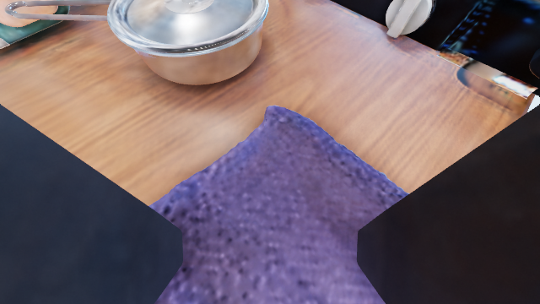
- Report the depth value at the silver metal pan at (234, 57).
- About 11.4 cm.
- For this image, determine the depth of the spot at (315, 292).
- About 6.8 cm.
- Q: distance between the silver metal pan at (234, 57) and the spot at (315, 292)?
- About 12.6 cm.
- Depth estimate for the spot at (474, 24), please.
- About 12.5 cm.
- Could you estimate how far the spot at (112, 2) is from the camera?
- About 11.6 cm.
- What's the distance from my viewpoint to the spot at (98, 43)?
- About 14.6 cm.
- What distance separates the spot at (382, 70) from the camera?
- About 13.6 cm.
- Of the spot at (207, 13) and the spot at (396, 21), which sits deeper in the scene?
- The spot at (396, 21).
